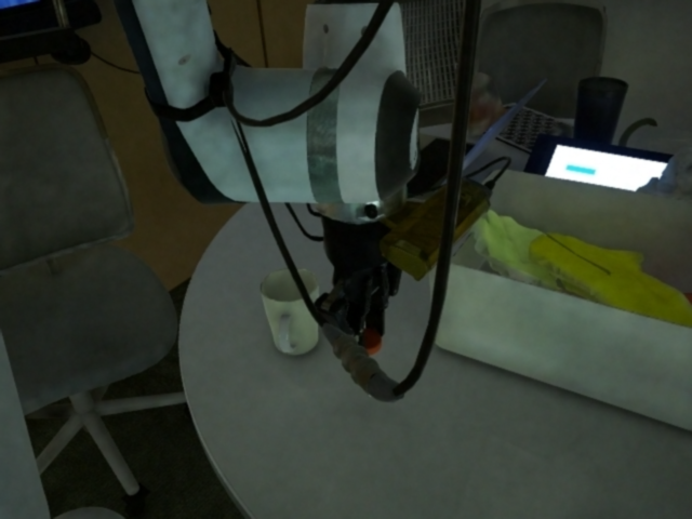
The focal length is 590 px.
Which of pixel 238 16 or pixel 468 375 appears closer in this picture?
pixel 468 375

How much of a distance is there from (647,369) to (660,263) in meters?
0.285

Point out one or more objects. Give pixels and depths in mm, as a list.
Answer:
- dark tumbler (588, 123): 1151 mm

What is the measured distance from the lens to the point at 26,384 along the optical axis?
1.209 metres

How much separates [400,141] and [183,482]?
139.7 centimetres

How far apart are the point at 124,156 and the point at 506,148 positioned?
1.205 m

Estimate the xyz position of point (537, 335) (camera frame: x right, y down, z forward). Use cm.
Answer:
(24.2, 9.6, 74.2)

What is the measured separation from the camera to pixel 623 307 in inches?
29.61

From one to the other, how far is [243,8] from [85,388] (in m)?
1.497

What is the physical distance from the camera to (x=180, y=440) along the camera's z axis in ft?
5.397

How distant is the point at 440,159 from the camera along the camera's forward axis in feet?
4.441

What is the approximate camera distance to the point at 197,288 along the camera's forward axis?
1.009 m

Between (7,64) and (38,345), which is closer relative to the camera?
(38,345)

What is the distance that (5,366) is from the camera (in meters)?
0.073

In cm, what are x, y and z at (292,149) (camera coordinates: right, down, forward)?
(-3.5, -7.2, 38.5)

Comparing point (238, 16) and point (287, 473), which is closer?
point (287, 473)

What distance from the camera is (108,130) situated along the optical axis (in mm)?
1827

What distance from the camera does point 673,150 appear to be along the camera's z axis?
129.4cm
